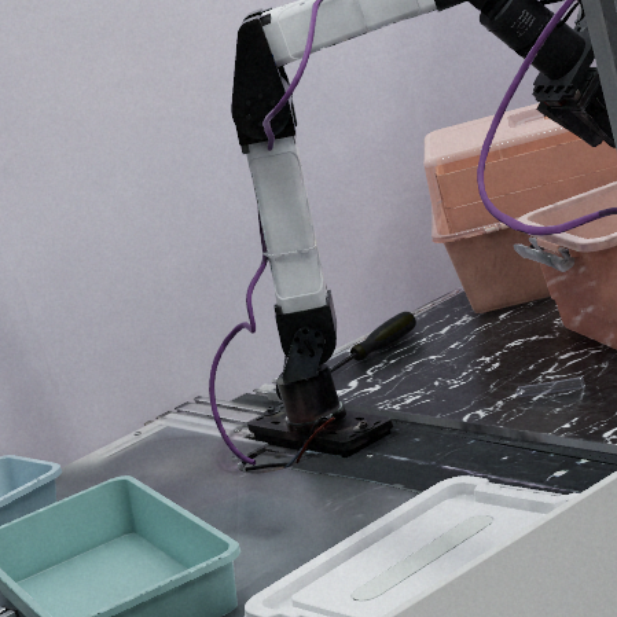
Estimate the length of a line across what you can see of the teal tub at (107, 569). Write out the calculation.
Actual size: about 20.4 cm
Edges: (22, 612), (209, 524)
Size in pixels = sqrt((209 - 22)^2 + (612 - 524)^2) = 207 px
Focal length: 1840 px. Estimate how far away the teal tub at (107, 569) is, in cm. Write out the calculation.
Distance from the camera = focal length * actual size / size in pixels = 1840 * 20.4 / 207 = 181.3 cm
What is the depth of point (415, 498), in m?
1.789
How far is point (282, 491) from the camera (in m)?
1.977
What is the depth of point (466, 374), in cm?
216.9
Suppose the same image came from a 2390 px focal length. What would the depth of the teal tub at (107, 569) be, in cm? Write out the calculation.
Distance from the camera = focal length * actual size / size in pixels = 2390 * 20.4 / 207 = 235.5 cm
